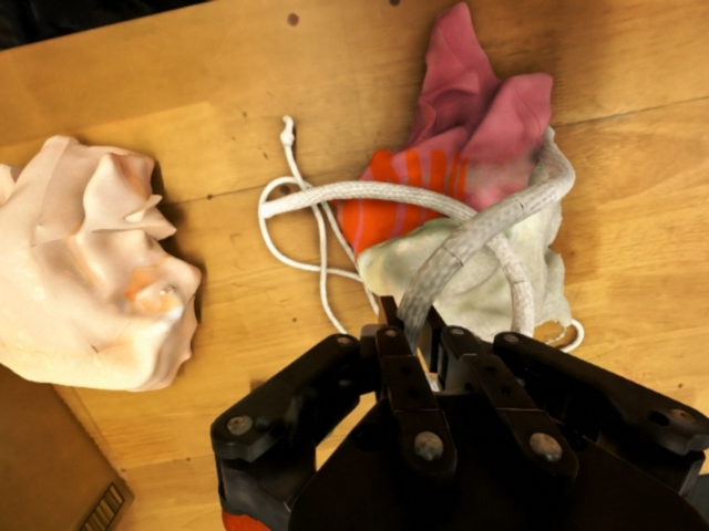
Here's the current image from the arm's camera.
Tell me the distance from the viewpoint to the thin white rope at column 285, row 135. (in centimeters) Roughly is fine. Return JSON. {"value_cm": 27}
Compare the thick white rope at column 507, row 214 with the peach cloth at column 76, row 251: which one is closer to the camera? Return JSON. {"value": "thick white rope"}
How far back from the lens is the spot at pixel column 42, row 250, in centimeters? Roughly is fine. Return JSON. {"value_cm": 22}
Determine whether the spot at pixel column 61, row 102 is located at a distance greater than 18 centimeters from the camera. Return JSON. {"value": true}
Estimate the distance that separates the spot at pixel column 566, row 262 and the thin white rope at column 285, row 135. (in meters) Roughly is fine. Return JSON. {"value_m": 0.29}
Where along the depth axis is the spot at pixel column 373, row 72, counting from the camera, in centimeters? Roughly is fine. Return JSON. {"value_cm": 27}
